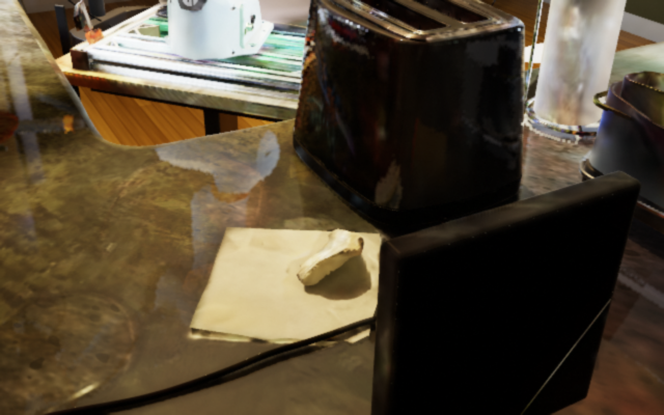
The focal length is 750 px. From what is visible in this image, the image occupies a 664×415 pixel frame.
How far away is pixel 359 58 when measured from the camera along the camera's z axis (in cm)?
71.2

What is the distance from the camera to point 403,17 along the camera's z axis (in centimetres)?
76.1

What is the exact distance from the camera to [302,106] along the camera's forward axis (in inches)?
33.26

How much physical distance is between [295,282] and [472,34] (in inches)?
10.68

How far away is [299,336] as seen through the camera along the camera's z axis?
595mm

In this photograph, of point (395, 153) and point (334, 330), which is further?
point (395, 153)

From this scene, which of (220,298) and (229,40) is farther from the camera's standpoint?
(229,40)

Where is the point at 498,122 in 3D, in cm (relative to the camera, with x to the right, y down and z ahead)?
(16.1, -8.2, 72.8)

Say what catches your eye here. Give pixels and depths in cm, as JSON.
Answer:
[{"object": "toaster", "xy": [408, 112], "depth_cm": 68.4}, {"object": "crumpled tissue", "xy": [313, 273], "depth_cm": 64.3}]

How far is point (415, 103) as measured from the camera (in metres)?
0.68

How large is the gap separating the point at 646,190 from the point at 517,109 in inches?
5.58

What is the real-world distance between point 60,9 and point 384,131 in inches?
38.86

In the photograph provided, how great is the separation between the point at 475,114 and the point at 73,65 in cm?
95.1

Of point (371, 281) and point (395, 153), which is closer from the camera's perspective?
point (371, 281)

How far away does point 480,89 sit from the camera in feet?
2.30

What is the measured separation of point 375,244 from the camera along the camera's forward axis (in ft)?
2.32

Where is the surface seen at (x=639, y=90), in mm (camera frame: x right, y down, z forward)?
(281, -107, 691)

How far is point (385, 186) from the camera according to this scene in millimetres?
721
